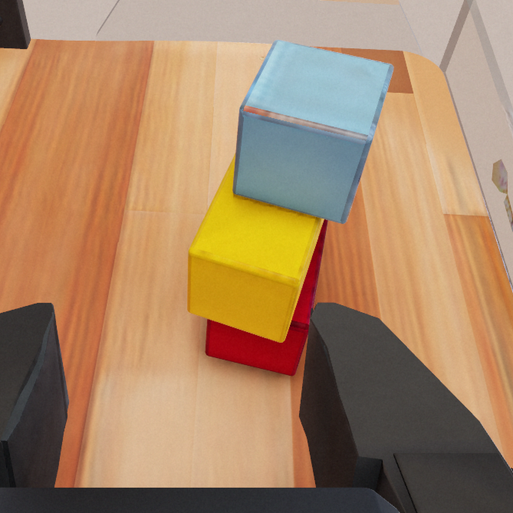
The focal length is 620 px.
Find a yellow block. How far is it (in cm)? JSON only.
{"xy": [235, 274], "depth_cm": 14.9}
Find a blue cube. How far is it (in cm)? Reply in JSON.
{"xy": [326, 130], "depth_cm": 13.4}
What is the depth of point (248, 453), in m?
0.178
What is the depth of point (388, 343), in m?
0.095
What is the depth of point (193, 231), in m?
0.229
